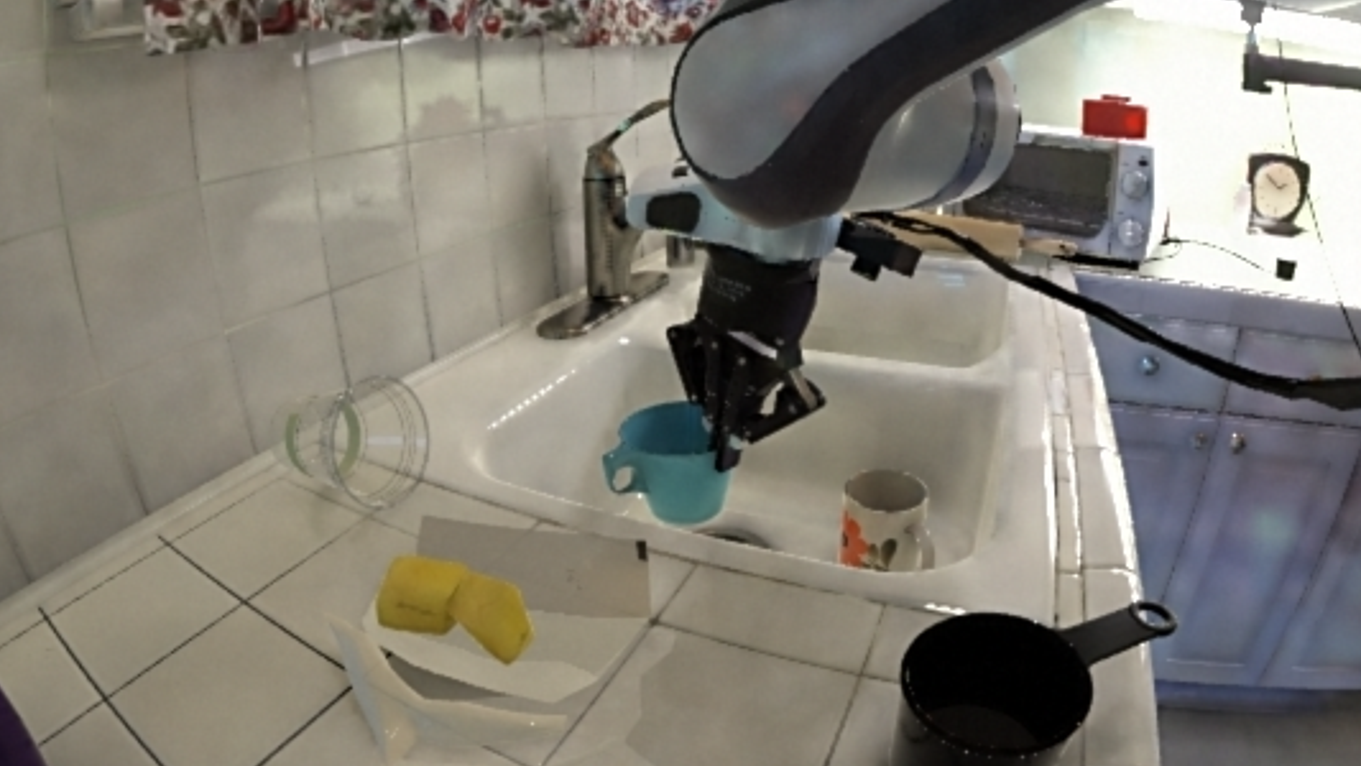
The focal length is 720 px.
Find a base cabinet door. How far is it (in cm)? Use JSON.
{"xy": [1232, 563], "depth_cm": 100.5}
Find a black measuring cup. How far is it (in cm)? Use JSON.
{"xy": [974, 759], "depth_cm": 20.4}
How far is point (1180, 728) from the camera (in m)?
1.094
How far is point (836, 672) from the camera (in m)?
0.317
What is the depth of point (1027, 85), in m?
1.473
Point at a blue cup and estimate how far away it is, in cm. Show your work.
Pixel: (644, 445)
Edge pixels: (637, 411), (694, 525)
Apparent span = √((694 − 637)² + (525 − 411)²) = 127 px
Actual span ≈ 10.3 cm
Depth = focal length × actual span ÷ apparent span = 720 × 10.3 ÷ 127 = 58.4 cm
